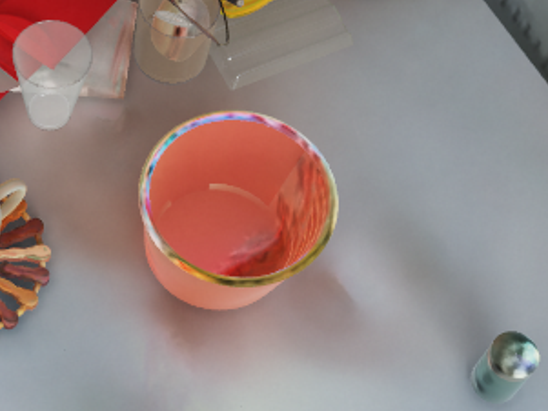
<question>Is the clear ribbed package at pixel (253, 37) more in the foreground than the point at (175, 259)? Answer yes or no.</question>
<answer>no</answer>
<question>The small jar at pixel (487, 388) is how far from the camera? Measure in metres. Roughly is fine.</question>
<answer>Approximately 1.5 m.</answer>
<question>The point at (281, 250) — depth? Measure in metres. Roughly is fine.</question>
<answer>That's 1.5 m.</answer>
